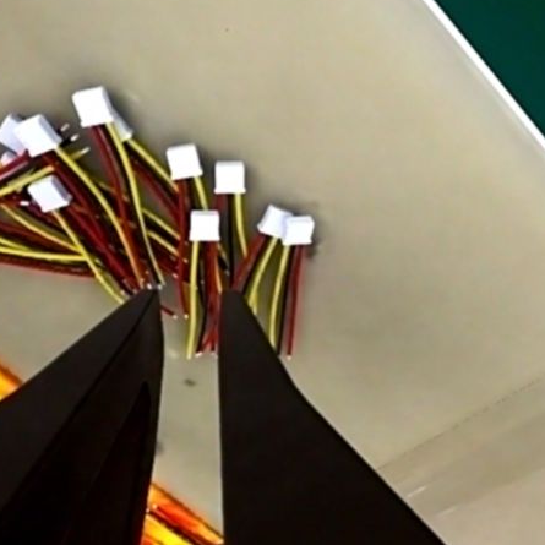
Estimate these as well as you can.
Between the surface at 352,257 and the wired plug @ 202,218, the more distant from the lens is the surface at 352,257.
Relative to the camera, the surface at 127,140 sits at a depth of 10.1 centimeters.
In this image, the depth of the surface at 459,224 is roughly 12.4 centimeters.
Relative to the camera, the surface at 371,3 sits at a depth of 9.2 centimeters.
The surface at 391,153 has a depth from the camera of 11.1 centimeters.
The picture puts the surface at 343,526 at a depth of 3.1 centimeters.
